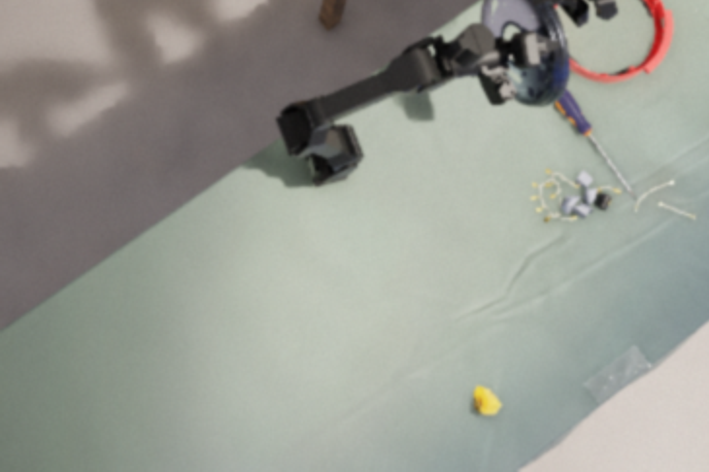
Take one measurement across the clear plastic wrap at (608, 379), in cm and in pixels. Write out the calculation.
Physical size: about 12.4 cm
Opposite edges: (591, 394), (642, 354)
Size in the image = sqrt((642 - 591)^2 + (394 - 354)^2) = 65 px
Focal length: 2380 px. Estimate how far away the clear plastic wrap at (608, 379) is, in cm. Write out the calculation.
Distance from the camera = focal length * physical size / size in the image = 2380 * 12.4 / 65 = 454.0 cm
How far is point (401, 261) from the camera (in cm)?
440.4
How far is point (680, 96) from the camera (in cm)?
456.8
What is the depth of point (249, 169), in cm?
440.5
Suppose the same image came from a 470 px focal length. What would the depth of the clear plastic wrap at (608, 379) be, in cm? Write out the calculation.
Distance from the camera = focal length * physical size / size in the image = 470 * 12.4 / 65 = 89.7 cm
